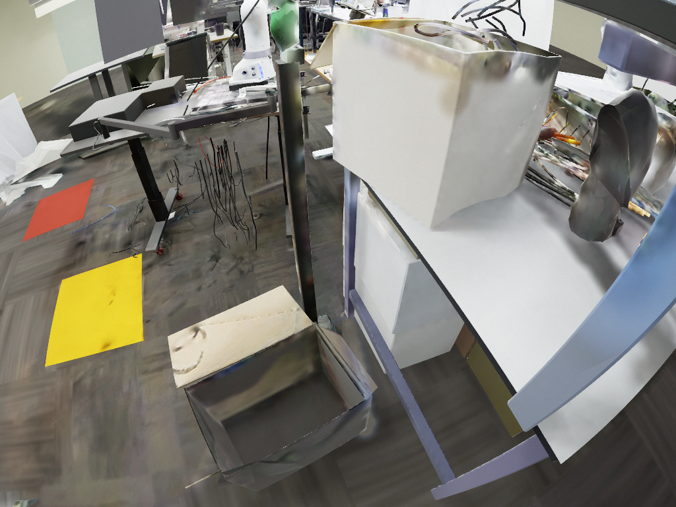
Would the dark grey box at pixel (152,94) be farther from the viewpoint than point (189,342)? Answer: yes
please estimate depth for point (428,292)
Answer in cm. Just the number. Answer: 95.6
Depth to point (377,278), please. Answer in cm. Just the number. Answer: 107.1
Find out if point (397,286) is farther than 52 cm from the camera Answer: yes
The dark grey box at pixel (152,94) is how far from point (263,98) in cm? Just the number. Answer: 60.3
Depth-wise, which is further back, point (396,309) or point (158,124)? Answer: point (158,124)
